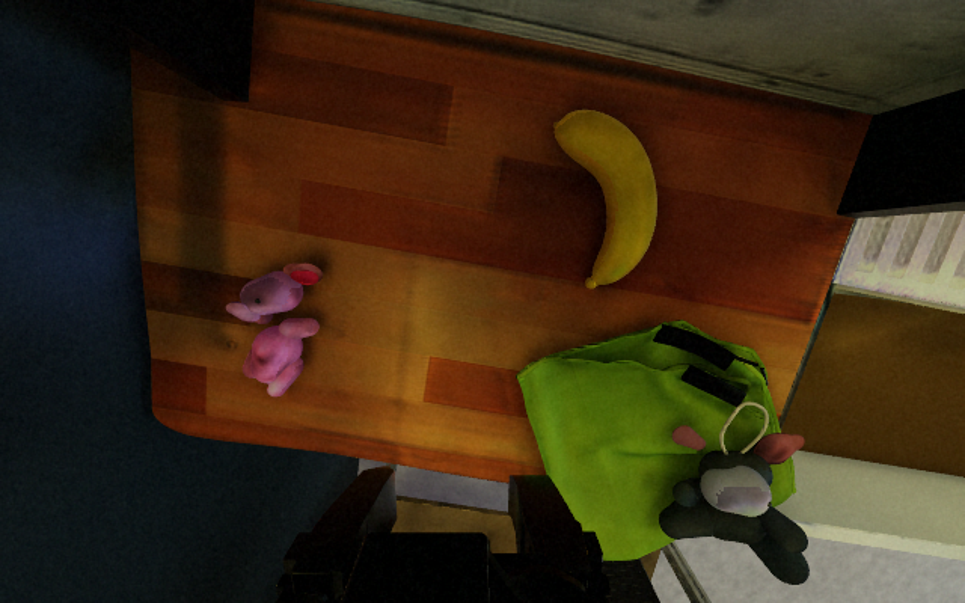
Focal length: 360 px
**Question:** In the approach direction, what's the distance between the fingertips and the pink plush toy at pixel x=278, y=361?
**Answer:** 4.7 cm

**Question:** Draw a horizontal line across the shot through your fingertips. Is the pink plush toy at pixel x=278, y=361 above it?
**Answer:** yes

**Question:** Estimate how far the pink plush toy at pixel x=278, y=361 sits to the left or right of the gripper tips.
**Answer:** 9.8 cm left

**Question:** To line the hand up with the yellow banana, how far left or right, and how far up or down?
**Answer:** 8.1 cm right; 13.4 cm up

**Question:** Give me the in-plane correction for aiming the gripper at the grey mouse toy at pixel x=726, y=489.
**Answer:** 13.6 cm right; 2.3 cm down

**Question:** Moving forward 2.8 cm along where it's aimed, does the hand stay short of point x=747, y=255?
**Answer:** yes

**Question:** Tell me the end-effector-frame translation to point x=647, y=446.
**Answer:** 11.0 cm right; 2.1 cm down; 5.5 cm forward

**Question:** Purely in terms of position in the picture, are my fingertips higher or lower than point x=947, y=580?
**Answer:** higher

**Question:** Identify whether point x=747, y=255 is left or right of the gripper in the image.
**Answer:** right

